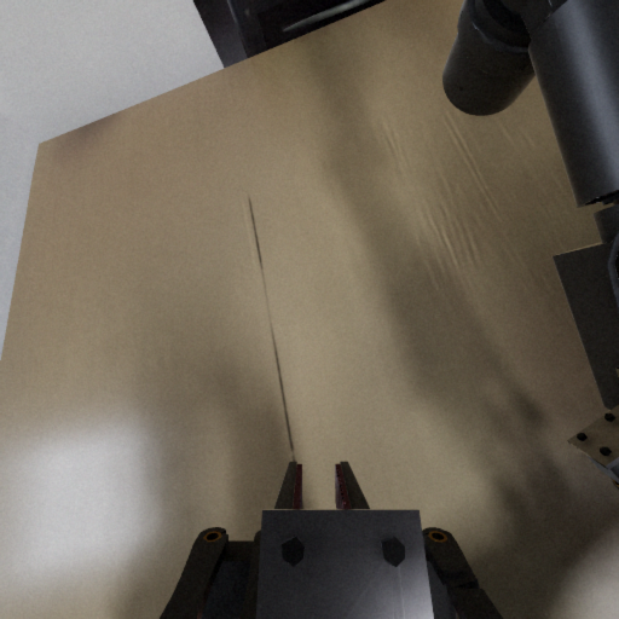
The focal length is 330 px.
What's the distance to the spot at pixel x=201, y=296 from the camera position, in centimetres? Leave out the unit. 42.0
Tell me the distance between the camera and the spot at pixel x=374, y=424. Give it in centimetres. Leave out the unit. 31.8
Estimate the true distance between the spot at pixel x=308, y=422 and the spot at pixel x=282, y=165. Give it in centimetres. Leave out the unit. 34.6
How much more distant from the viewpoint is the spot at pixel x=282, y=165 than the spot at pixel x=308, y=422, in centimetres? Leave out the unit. 13.0
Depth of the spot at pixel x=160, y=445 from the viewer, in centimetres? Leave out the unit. 36.4
